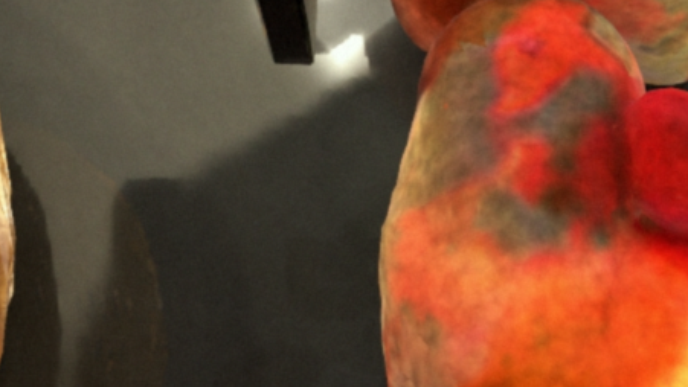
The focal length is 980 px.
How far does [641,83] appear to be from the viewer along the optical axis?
0.625ft

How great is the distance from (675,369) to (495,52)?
0.215 feet

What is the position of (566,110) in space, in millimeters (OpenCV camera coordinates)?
(40, -15, 171)

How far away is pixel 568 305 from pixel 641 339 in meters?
0.015

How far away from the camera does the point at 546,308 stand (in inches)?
6.32

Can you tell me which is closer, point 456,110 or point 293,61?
point 293,61

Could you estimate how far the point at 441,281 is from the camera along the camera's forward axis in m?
0.172

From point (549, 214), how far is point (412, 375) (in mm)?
38

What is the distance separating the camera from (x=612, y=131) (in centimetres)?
17.5

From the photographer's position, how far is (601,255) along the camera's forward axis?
166 mm

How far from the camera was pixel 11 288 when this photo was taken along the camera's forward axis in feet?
0.604

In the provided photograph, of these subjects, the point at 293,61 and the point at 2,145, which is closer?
the point at 293,61

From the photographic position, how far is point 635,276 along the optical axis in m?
0.169

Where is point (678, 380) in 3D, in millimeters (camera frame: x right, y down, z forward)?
(56, 31, 162)

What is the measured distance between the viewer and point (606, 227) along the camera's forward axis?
16.8 cm

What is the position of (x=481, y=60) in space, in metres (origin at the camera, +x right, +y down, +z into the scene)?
(0.026, -0.025, 0.183)

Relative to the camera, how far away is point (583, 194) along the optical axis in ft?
0.546

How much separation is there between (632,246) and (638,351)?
0.065ft

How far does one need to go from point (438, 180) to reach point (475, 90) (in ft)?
0.061
